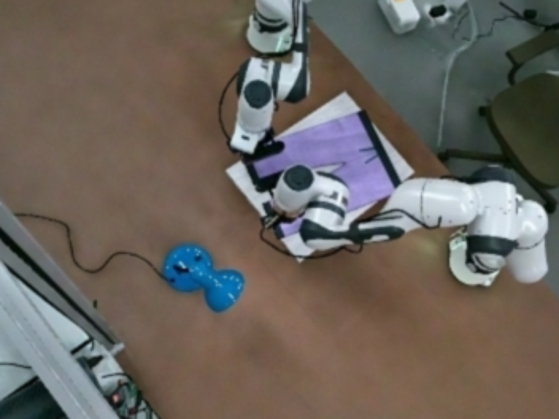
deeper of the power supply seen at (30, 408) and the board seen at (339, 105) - The board.
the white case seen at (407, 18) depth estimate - 2.99 m.
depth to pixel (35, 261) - 0.83 m.
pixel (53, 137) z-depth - 1.92 m.
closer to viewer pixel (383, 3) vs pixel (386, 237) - Pixel (386, 237).
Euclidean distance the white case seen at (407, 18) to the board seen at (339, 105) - 1.29 m.
